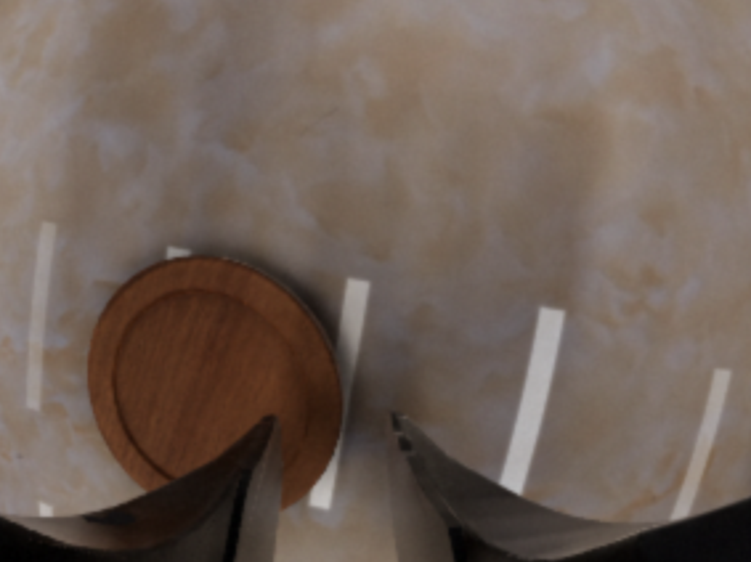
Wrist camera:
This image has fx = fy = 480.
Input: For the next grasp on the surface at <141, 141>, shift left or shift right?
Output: left
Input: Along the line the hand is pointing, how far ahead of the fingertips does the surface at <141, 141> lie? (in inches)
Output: about 3.0 inches
